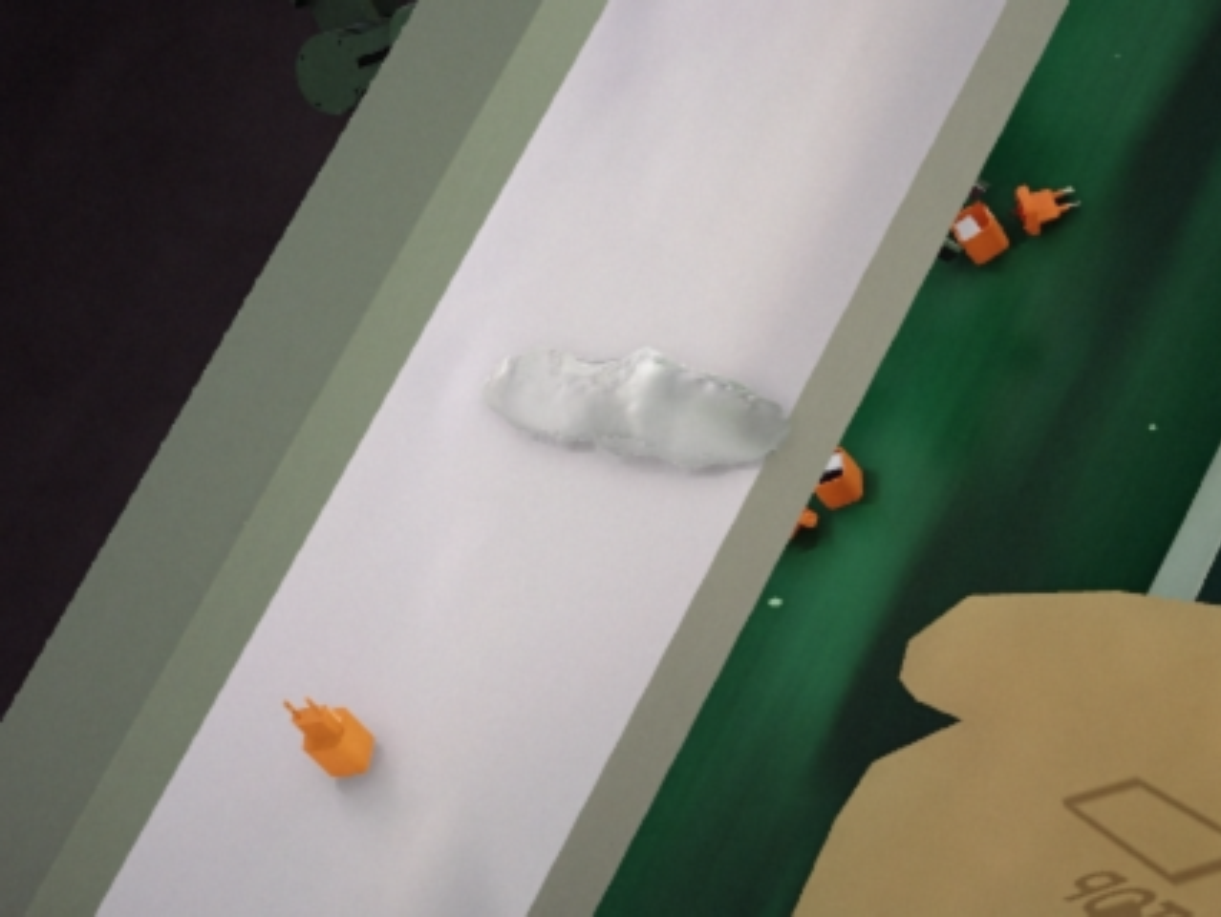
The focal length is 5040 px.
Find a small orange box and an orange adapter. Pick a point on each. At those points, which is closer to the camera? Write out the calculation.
Small orange box: pixel (978, 219), depth ~ 411.9 cm
Orange adapter: pixel (331, 749), depth ~ 343.3 cm
Depths: 343.3 < 411.9
Closer to the camera: orange adapter
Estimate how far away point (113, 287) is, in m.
5.847
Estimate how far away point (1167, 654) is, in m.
3.651
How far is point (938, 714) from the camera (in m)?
3.862
